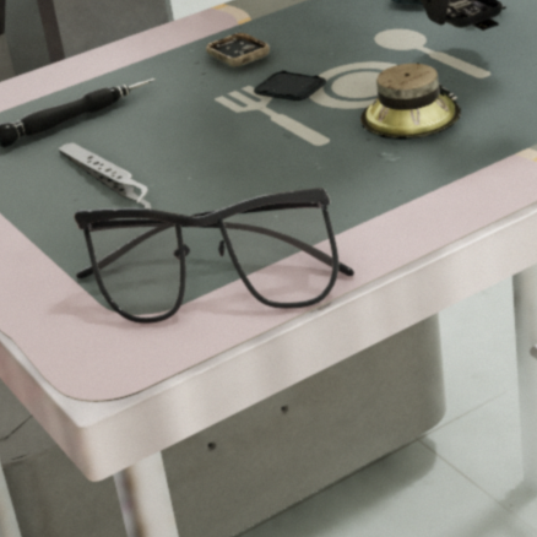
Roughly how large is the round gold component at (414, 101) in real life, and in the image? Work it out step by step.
Physical span ≈ 4.8 cm
Edge pixels: (374, 101), (454, 101)
Span in the image = 454 − 374 = 80 px
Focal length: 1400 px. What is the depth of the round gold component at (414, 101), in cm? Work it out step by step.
Distance from the camera = focal length × physical span / span in the image = 1400 × 4.8 / 80 = 84.0 cm
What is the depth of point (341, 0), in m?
1.025
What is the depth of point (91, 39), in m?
1.206
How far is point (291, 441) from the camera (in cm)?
132.6
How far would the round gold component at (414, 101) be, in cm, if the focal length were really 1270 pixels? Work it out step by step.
Distance from the camera = focal length × physical span / span in the image = 1270 × 4.8 / 80 = 76.2 cm
